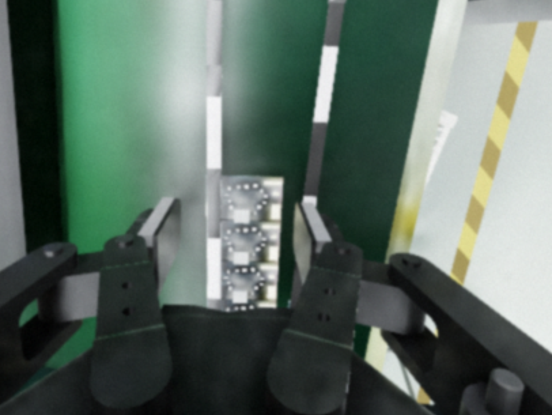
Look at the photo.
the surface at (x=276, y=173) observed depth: 171 mm
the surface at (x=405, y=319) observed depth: 112 mm
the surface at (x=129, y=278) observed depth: 85 mm
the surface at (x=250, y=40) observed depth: 143 mm
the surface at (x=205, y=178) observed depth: 170 mm
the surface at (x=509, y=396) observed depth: 75 mm
